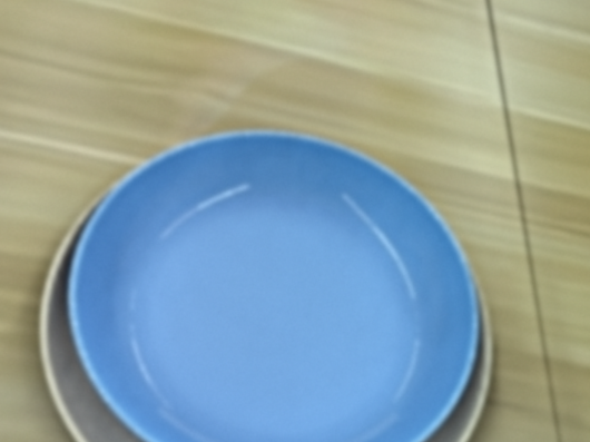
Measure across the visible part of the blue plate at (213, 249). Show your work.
Real size ≈ 19.3 cm
Edge pixels: (70, 310), (477, 310)
Size in the image = 477 − 70 = 407 px
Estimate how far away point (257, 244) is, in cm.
33.6
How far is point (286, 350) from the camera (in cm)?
30.3
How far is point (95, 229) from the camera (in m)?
0.284
